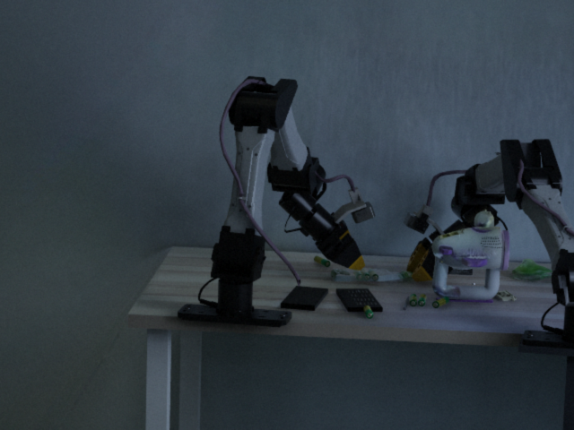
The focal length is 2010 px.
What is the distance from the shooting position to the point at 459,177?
394.0 centimetres

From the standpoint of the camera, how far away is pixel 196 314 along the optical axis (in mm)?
3606

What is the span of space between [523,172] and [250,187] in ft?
1.653

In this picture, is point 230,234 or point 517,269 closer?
point 230,234

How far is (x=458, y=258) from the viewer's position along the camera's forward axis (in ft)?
12.323

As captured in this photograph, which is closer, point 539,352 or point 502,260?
point 539,352

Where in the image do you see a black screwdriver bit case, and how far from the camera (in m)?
[361, 296], 3.781 m

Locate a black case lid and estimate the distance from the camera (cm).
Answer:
(308, 296), 376.9 cm

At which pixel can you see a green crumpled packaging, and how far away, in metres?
(527, 267), 4.009 metres

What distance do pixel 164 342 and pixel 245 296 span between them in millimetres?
189

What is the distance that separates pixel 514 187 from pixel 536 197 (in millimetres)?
57

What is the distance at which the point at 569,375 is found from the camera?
3508mm

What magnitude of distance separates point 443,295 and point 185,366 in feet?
2.173

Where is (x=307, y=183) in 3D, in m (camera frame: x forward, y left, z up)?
(3.851, -0.039, 0.061)

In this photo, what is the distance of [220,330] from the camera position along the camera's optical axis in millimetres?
3628

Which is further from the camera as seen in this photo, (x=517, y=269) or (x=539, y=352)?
(x=517, y=269)

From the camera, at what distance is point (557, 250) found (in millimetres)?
3528

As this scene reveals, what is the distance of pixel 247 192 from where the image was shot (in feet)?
11.829

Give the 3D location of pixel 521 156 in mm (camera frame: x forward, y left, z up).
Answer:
(3702, -432, 108)

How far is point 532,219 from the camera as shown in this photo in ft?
11.974
